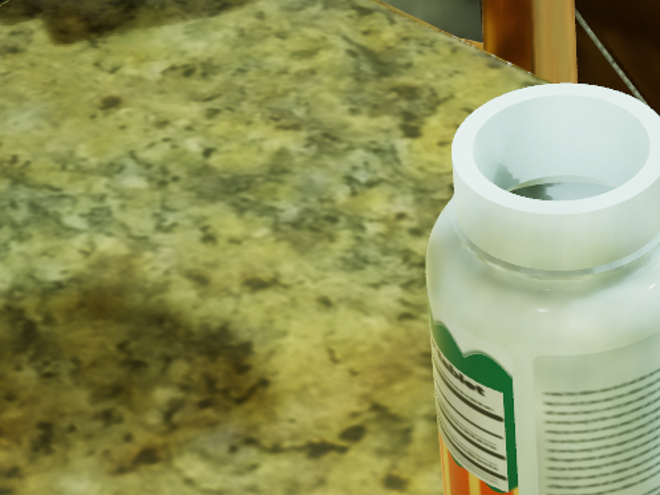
depth of the surface at x=140, y=327 - 53.8 centimeters
depth of the surface at x=555, y=51 - 122.9 centimeters
depth of the surface at x=157, y=25 - 63.7 centimeters
depth of the surface at x=64, y=313 - 54.5 centimeters
depth of the surface at x=426, y=388 - 51.4 centimeters
depth of the surface at x=79, y=149 - 59.5 centimeters
d(the surface at x=426, y=388, the surface at x=64, y=313) - 9.0 centimeters
